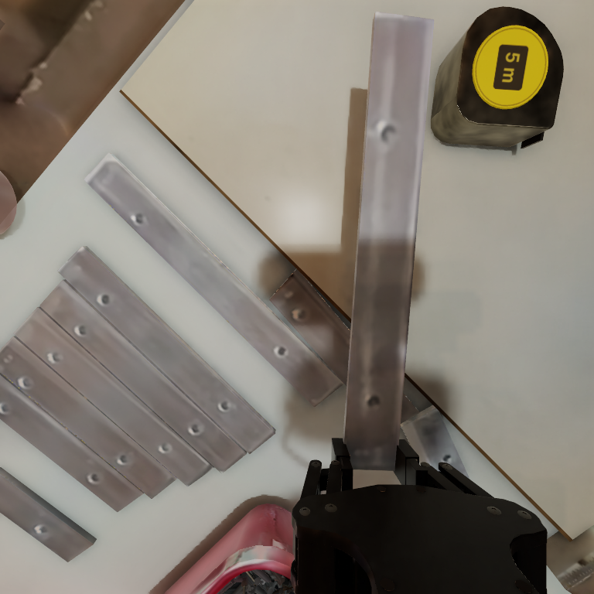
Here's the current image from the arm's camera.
Q: Depth of the loose metal bar @ [383, 366] from the viewer? (in meters)
A: Its depth is about 0.162 metres.
Q: Could you estimate how far the spot at pixel [484, 163] is from the camera? (in meters)
A: The depth is 0.206 metres.
Q: Please report the distance between the lens and the spot at pixel [469, 387]. (in meters)
A: Somewhere near 0.234 metres.
